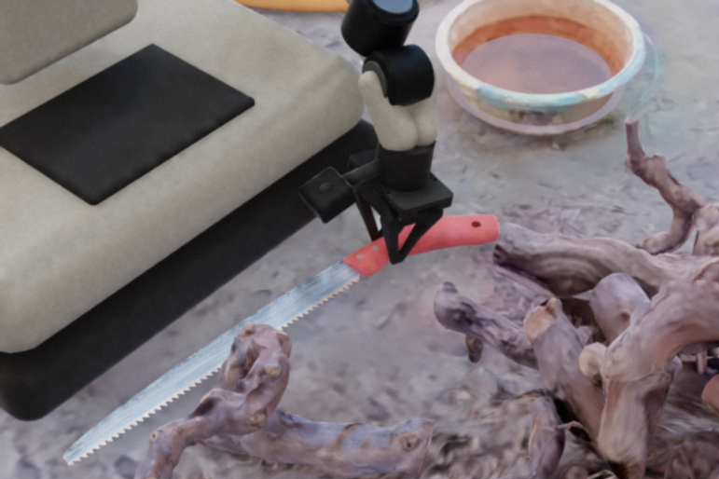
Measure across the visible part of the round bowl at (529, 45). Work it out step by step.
True span ~ 23.5 cm
Edges: (443, 68), (640, 68)
Span in pixels = 640 - 443 = 197 px
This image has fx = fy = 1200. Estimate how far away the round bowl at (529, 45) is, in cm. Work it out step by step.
Distance from the camera = focal length * true span / span in pixels = 1200 * 23.5 / 197 = 143.1 cm
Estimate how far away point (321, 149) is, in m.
1.24
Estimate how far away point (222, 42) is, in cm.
124.1
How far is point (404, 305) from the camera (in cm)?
126.1
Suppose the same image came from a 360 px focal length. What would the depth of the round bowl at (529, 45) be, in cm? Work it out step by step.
Distance from the camera = focal length * true span / span in pixels = 360 * 23.5 / 197 = 42.9 cm
